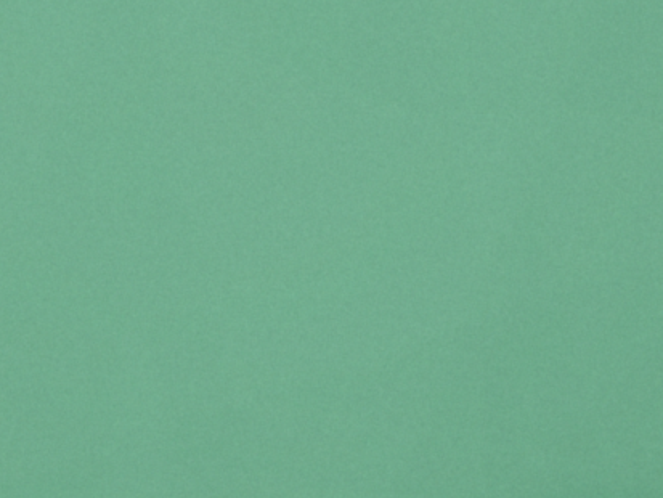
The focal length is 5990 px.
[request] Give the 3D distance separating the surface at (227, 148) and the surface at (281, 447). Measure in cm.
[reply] Around 3.7 cm.
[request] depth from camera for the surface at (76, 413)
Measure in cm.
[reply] Around 70.8 cm.
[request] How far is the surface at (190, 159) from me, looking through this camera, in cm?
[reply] Around 70.9 cm.
